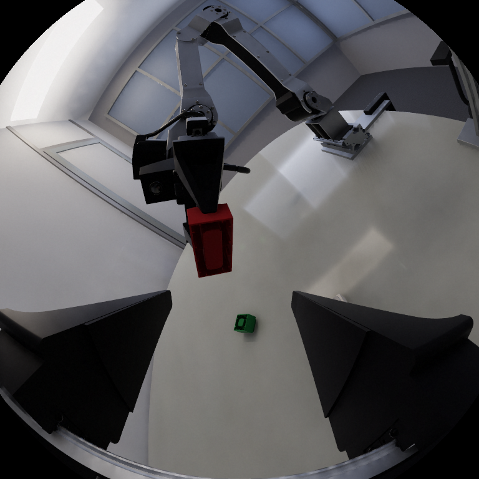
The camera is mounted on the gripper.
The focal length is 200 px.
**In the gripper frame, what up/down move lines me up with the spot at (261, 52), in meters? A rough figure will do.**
0.35 up

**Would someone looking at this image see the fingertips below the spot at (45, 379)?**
no

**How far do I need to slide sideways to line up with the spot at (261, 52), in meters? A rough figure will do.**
0.04 to the right

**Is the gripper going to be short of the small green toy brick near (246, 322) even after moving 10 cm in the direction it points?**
yes

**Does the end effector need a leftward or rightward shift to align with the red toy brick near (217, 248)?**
left

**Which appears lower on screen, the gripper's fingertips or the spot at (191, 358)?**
the spot at (191, 358)

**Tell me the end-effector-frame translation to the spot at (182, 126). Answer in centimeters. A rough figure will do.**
8 to the left / 16 up / 17 forward

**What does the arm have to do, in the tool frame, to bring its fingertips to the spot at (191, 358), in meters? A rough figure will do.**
0.12 to the left / 0.33 down / 0.27 forward

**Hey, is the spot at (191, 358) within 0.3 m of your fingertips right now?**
no

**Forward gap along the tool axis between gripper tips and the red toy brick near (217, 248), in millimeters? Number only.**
59

